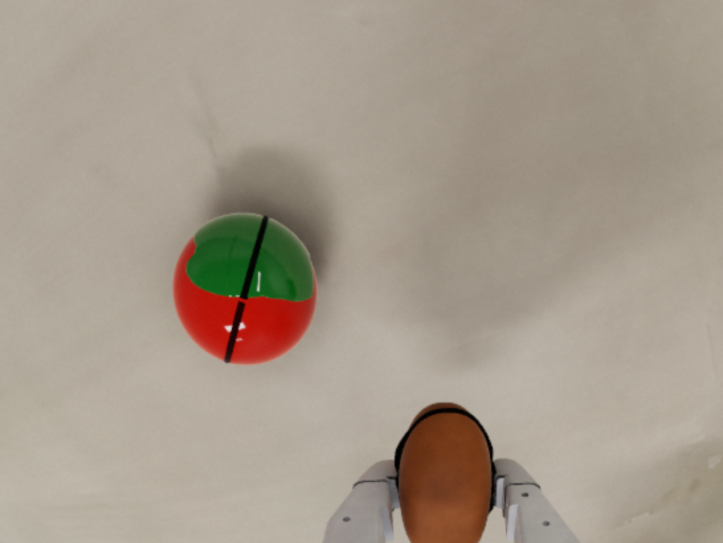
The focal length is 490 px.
Compare the depth of the spot at pixel <159, 454> and the brown oval toy at <437, 513>. Which is farther?
The spot at pixel <159, 454>
Could you work out the distance between the brown oval toy at <437, 513> and the spot at pixel <229, 148> (mm)? Spell it out.
One hundred twelve millimetres
Next: depth of the spot at pixel <54, 443> minus depth of the spot at pixel <449, 8>. [mm] Spell it out.
One hundred one millimetres
Depth of the spot at pixel <679, 121> from the viewer (mm)? Spell it out.
One hundred eleven millimetres
